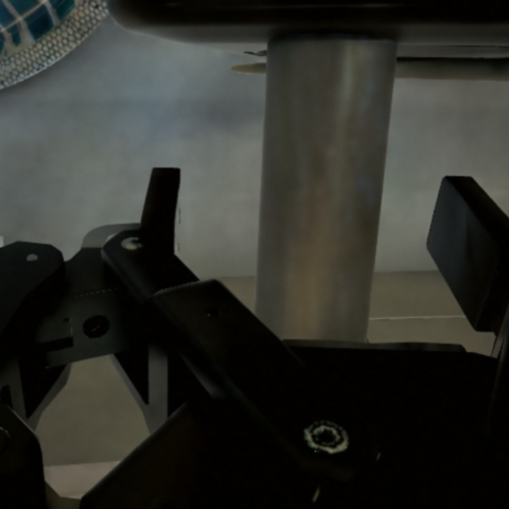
> In the direction the gripper is pointing, how far off is the point at (x=198, y=85) in centimetres?
40.7 centimeters
> How far forward along the gripper's axis does the point at (x=178, y=44) sit relative to the gripper's fingertips in centimetres?
41.2 centimeters
> You're trying to reach the point at (x=178, y=44). Move left or right?
left
> Tell me how the hand must move, in its own frame, to be at the point at (x=224, y=214). Use centimetres.
0.4 centimeters to the left; 20.2 centimeters down; 38.1 centimeters forward
> left/right distance from the fingertips to the point at (x=198, y=85)
Use centimetres.
3.0 centimeters to the left
